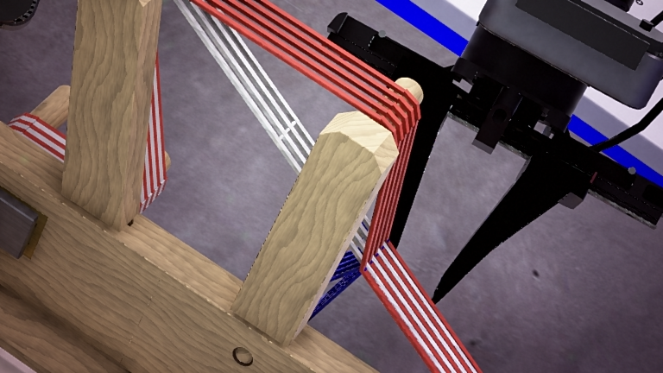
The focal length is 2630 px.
Determine whether the surface at (313,235) is located at a distance greater than 3 m from the camera. Answer: no
So how far is the surface at (270,113) from the warp at (396,284)? Answer: approximately 0.094 m
Depth to the warp at (396,284), please. Answer: approximately 1.138 m
I want to know how far the surface at (66,300) is from the surface at (568,191). Answer: approximately 0.228 m
Can you tell how far the surface at (639,310) is from the camera? Answer: approximately 1.356 m
I need the actual distance from the surface at (313,235) to the surface at (591,116), not the on-screen one. Answer: approximately 0.415 m
how far is it the surface at (639,310) to the surface at (480,147) Answer: approximately 0.204 m
